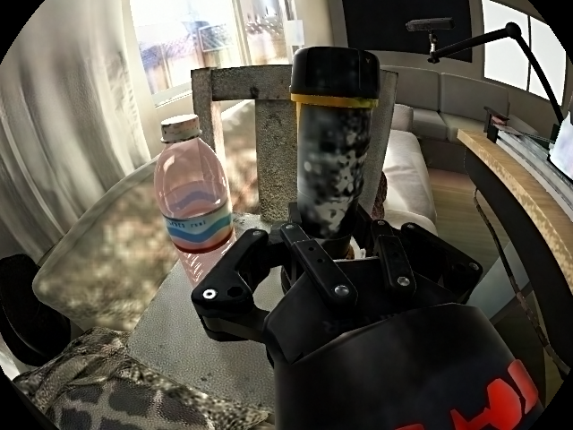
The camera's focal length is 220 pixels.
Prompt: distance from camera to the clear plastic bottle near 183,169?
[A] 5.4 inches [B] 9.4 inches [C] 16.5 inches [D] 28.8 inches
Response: [A] 5.4 inches

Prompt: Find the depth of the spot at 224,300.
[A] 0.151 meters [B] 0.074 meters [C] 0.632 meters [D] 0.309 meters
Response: [B] 0.074 meters

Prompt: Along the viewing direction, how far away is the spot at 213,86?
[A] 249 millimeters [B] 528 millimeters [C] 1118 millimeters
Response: [A] 249 millimeters

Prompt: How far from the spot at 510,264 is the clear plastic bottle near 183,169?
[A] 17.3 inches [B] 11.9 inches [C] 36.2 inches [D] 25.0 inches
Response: [D] 25.0 inches

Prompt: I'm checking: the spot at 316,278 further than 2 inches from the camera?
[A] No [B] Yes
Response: [B] Yes

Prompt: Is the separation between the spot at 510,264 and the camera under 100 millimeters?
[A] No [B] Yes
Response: [A] No

